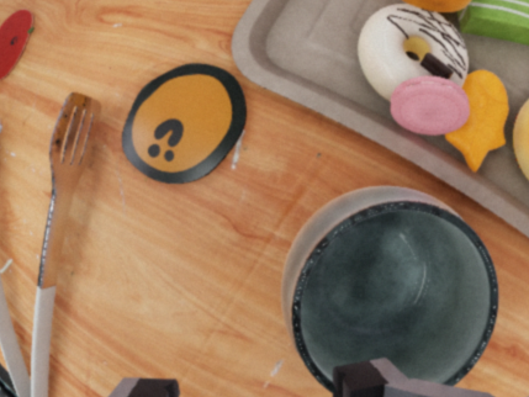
[INFO] fingertips to the grey cup @ (428, 284) along approach axis (millimeters): 92
[INFO] TCP aim correction toward the grey cup @ (428, 284) (millimeters; count right and down as positive): +103, -10
[INFO] the green toy pastry @ (501, 16) left/right from fingers (millimeters; count right as positive): +160
[INFO] point (481, 48) left-right relation to gripper: right
[INFO] viewer distance to the green toy pastry @ (501, 16) (millimeters): 152
[INFO] fingertip advance needed to reach point (481, 48) (millimeters): 87
